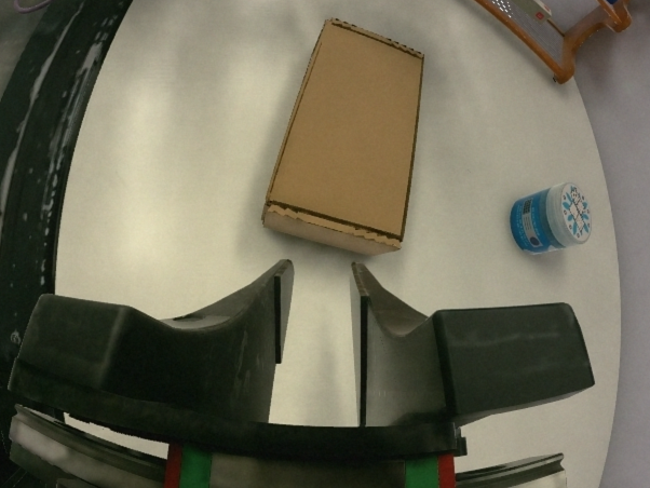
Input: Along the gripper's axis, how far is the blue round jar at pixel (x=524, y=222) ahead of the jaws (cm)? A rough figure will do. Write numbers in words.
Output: eleven centimetres
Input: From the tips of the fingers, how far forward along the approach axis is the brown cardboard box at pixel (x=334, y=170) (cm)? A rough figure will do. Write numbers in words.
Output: eight centimetres
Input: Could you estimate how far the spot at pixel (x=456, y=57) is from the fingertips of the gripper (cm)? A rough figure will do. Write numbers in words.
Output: thirty-four centimetres
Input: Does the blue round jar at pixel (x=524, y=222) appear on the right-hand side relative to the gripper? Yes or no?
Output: yes
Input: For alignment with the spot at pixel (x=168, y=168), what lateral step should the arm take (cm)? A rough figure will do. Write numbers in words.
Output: left: thirteen centimetres
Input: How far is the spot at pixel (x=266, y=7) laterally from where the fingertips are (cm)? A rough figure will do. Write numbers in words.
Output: left: seven centimetres
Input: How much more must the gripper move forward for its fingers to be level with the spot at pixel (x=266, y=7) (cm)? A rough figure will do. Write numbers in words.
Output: twenty-eight centimetres
